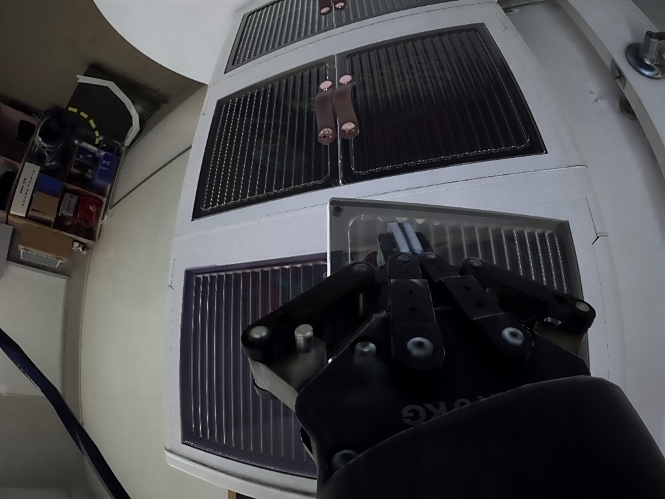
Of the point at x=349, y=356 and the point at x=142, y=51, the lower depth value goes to the point at x=349, y=356.
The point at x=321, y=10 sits 39.5 centimetres from the camera.
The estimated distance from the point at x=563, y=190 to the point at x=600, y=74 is 59.2 centimetres.
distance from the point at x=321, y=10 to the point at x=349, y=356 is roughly 51.3 centimetres
